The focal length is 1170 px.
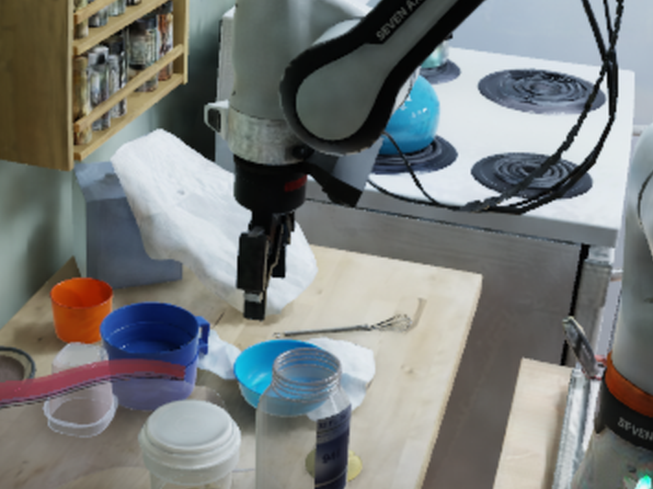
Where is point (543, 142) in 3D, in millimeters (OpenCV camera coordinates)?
(377, -177, 2028)

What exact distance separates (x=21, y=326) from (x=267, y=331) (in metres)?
0.30

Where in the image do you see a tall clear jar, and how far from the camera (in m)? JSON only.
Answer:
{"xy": [317, 427], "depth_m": 0.991}

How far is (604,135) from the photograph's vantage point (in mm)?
1117

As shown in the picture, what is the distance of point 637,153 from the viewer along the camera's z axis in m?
1.08

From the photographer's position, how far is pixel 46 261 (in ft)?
5.02

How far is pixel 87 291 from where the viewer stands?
1403 mm

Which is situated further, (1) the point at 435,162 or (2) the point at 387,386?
(1) the point at 435,162

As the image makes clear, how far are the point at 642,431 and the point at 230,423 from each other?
0.38m

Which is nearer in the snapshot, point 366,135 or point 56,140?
point 366,135

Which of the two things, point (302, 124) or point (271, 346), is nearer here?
point (302, 124)

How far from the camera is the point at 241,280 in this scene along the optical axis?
1.14 m

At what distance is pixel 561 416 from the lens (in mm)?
1382

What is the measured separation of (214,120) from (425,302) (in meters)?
0.46

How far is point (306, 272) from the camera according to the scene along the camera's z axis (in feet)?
4.78

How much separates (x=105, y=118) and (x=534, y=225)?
688 mm

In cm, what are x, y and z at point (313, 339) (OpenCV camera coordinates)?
(-1.5, 11.2, 138.0)

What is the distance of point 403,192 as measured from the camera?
5.893 feet
